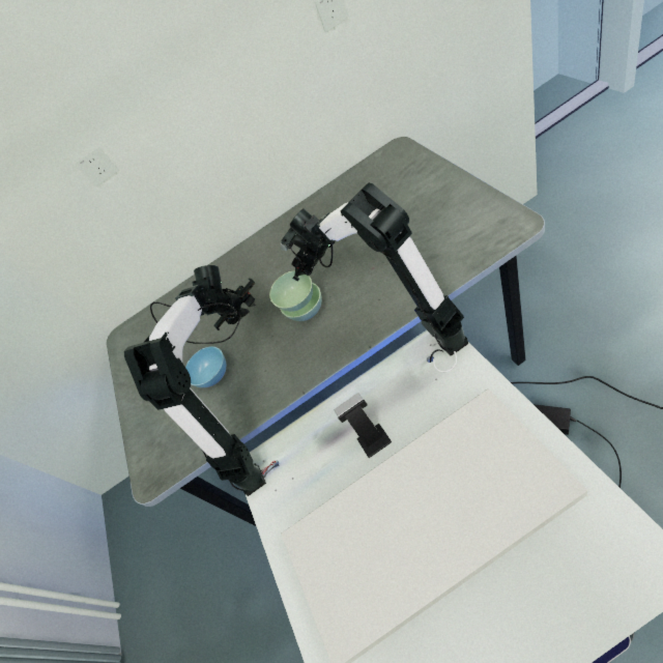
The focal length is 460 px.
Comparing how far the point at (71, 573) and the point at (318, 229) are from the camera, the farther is the point at (71, 573).
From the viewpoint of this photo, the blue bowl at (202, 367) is 4.7 ft away.
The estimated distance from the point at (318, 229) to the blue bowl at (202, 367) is 2.0 ft.
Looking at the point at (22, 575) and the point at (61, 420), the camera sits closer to the point at (22, 575).
